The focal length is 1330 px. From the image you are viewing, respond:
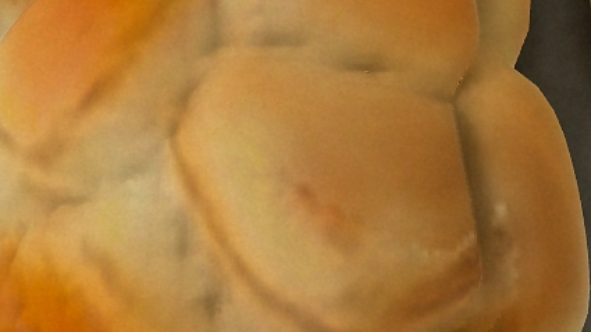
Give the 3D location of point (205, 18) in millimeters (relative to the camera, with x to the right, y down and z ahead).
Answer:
(-10, -16, 147)

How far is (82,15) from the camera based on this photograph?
14.7 cm

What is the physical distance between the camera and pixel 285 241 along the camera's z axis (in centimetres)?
13.7

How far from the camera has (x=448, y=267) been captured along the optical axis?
138 millimetres

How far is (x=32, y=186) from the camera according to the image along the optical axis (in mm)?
148

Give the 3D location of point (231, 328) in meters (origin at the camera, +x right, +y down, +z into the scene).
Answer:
(-0.007, 0.017, 0.139)

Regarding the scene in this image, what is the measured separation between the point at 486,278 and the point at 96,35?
5.0cm

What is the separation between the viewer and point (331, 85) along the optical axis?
0.142 metres

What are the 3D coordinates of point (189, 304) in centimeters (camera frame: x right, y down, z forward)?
(-1.1, 1.5, 14.0)

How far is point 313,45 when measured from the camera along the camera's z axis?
145 millimetres

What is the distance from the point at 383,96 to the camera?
143 mm

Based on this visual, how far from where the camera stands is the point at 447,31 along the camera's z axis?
14.7 cm

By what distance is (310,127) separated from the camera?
14.0 cm
